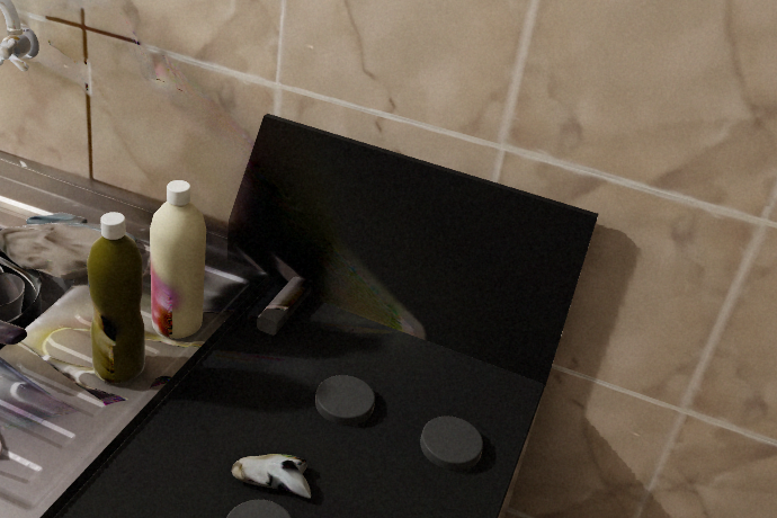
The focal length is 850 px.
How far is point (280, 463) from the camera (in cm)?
107.3
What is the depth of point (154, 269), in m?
1.222
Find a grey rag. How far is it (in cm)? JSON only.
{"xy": [27, 247], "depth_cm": 135.1}
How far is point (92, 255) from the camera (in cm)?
109.1
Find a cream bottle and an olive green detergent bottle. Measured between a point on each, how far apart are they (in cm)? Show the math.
Cream bottle: at (173, 274), depth ≈ 121.1 cm
Olive green detergent bottle: at (112, 330), depth ≈ 113.8 cm
Difference across the image ≈ 9.6 cm
Depth difference = 121.1 - 113.8 = 7.3 cm
Total distance = sqrt(difference across the image^2 + depth difference^2) = sqrt(9.6^2 + 7.3^2) = 12.1 cm
